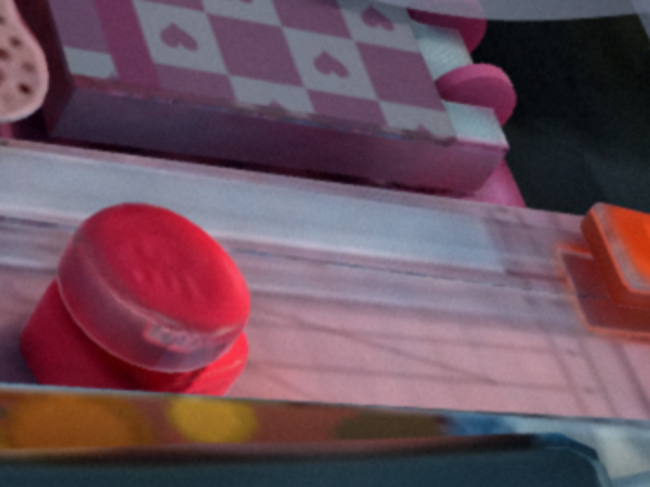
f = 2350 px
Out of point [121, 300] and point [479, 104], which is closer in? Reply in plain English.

Point [121, 300] is closer to the camera.

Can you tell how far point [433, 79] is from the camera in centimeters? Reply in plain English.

51.5 cm or so.

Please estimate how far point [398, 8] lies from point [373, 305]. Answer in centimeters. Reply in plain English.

Close to 9.0 cm.

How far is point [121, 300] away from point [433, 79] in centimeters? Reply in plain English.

Close to 15.3 cm.

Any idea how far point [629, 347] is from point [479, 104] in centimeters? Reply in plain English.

Straight line: 6.5 cm.

